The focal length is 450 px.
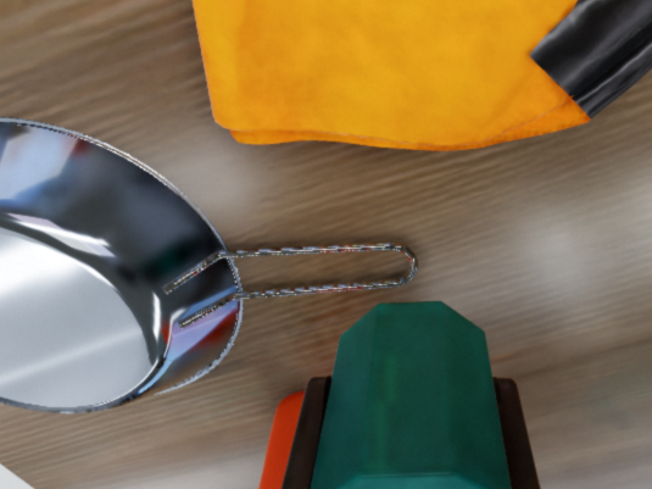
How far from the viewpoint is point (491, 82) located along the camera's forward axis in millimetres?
99

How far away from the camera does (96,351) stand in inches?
7.41

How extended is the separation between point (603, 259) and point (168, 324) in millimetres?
159

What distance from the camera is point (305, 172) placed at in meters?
0.15

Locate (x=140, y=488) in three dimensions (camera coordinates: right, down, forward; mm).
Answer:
(-90, 123, 294)

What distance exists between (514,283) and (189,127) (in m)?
0.13

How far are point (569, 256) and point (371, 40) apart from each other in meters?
0.11

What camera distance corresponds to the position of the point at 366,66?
10.8cm

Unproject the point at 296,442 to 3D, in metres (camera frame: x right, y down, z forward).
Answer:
(-0.003, 0.038, 0.103)

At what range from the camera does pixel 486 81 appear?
0.10m

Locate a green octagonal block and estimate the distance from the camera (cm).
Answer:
[391,485], 8.4 cm

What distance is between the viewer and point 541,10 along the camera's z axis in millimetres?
89

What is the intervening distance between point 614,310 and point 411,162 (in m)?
0.10

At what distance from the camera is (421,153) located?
0.464ft

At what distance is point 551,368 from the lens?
0.19 metres

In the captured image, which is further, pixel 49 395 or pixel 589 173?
pixel 49 395

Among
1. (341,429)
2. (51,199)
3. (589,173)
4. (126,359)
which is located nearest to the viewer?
(341,429)
